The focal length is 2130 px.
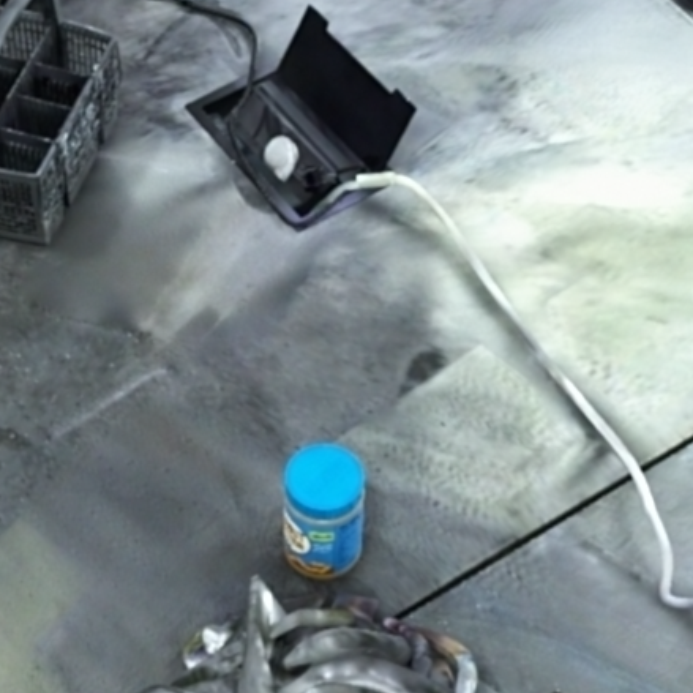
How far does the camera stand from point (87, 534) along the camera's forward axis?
2.045 meters

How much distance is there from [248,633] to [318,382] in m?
0.370

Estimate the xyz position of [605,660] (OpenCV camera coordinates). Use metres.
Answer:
(0.238, 0.289, 1.981)

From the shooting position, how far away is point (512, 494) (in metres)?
2.084

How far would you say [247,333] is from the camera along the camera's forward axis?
2.196 metres

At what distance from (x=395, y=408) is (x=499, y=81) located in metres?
0.475

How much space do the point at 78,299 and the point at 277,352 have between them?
0.220m

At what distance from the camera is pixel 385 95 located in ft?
7.586

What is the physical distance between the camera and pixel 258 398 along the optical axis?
84.52 inches

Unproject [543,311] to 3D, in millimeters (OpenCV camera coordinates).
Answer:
(205, -36, 2223)

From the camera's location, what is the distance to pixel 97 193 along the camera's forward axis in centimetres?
230.8

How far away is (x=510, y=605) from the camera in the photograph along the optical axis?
6.609 feet

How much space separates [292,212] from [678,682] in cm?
66.3

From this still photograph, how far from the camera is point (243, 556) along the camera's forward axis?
80.09 inches
